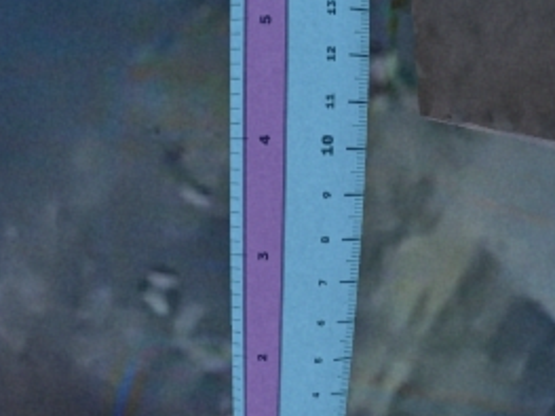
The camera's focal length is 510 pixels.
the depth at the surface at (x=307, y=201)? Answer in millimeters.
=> 109 mm.
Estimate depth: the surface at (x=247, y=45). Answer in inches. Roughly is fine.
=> 4 in.
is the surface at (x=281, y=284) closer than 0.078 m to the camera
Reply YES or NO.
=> NO.
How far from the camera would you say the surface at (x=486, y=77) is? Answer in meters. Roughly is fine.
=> 0.08 m.
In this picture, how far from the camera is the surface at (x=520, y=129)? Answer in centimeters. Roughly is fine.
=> 8 cm.
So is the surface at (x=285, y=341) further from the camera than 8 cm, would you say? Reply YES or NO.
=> YES.
